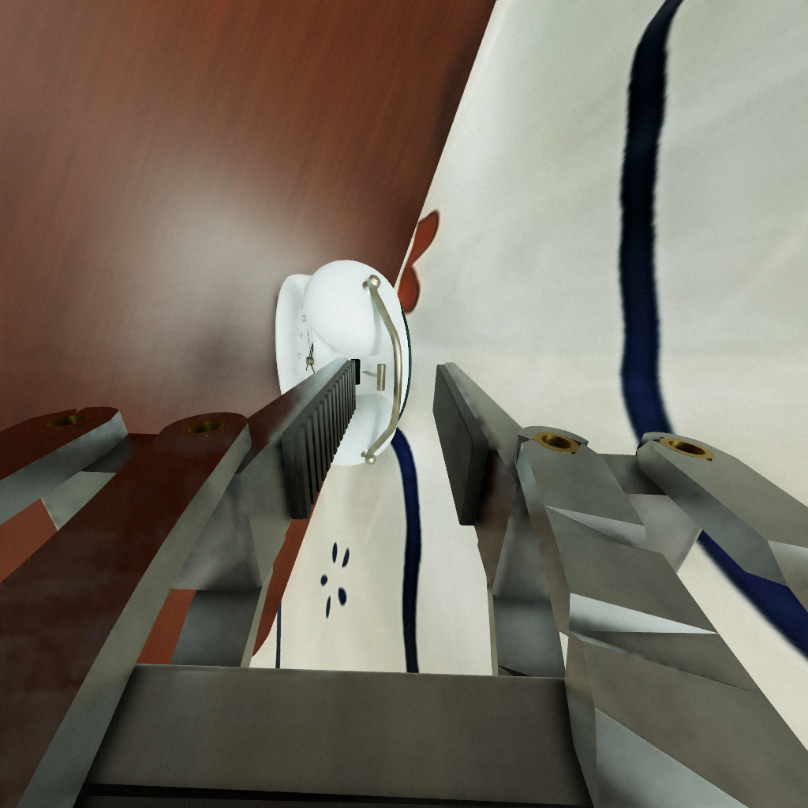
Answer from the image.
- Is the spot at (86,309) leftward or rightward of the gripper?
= left
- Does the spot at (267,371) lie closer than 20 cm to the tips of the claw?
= Yes
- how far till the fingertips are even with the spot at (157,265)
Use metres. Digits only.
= 0.095
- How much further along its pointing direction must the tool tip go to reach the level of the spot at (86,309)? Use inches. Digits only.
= 2.9
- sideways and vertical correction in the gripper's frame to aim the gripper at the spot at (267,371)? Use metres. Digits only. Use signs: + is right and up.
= -0.109, -0.024
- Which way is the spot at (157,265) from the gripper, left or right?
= left
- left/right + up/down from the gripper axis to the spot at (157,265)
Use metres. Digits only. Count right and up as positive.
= -0.158, 0.052
